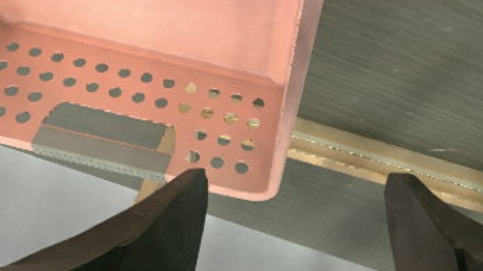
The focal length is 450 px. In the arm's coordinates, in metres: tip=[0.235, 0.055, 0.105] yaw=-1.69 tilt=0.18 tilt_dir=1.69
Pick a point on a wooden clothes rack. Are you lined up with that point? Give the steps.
Wooden clothes rack: pixel (310, 145)
Spot straight below the gripper: above the image
Offset right in the image ~ -0.021 m
Offset up in the image ~ -0.221 m
Image right, in the arm's axes = (cos(yaw), sin(yaw)) = (cos(-1.69), sin(-1.69)) = (-0.119, -0.993)
Image up, in the arm's axes = (-sin(yaw), cos(yaw)) = (0.993, -0.119)
Move = offset right * image right + offset up * image up = -0.021 * (-0.119, -0.993) + (-0.221) * (0.993, -0.119) = (-0.217, 0.047) m
Goal = tip + move = (0.235, 0.055) + (-0.217, 0.047) = (0.018, 0.102) m
Distance to move = sqrt((-0.217)**2 + 0.047**2) = 0.222 m
Lined up (within 0.02 m)? 0.222 >= 0.02, so no
